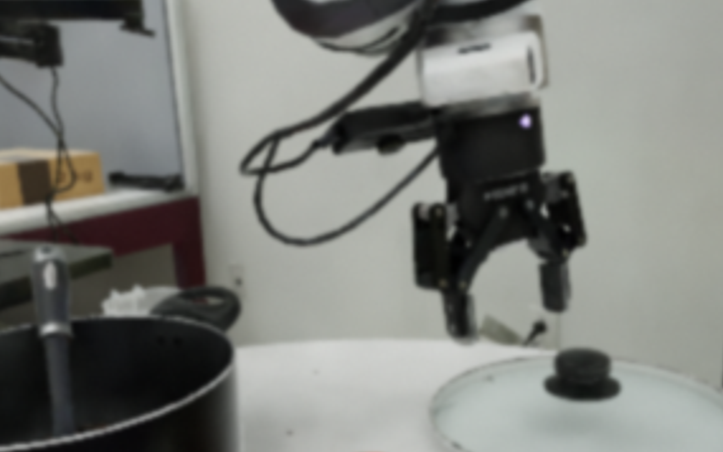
What margin of depth does pixel (105,234) have over the clear glass lid @ (599,425)? Spell it out.
Answer:
One hundred forty-nine centimetres
What margin of depth does pixel (138,209) have over the black ladle @ (57,308)? Spell it out.
Answer:
One hundred fifty-two centimetres
What margin of depth does pixel (168,196) have over pixel (602,52)? Spell it out.
Answer:
Sixty-eight centimetres
